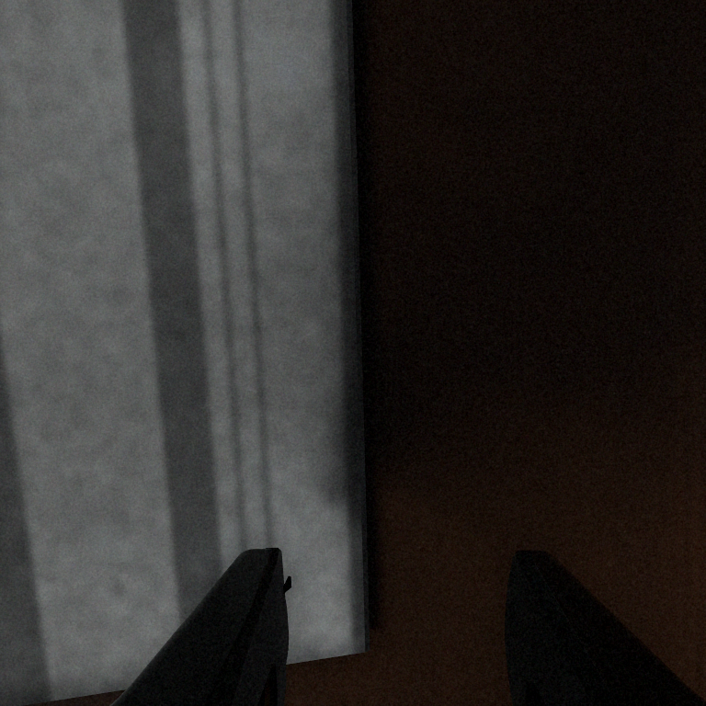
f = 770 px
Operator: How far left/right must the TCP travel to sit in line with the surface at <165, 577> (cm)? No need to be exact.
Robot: Left by 3 cm
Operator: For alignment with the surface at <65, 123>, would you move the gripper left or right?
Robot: Left
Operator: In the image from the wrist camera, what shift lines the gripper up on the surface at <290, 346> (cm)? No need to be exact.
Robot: Left by 1 cm / up by 2 cm
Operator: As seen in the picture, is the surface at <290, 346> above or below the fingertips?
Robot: Above
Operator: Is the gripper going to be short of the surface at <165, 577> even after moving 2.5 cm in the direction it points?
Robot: No
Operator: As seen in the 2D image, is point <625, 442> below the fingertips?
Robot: No
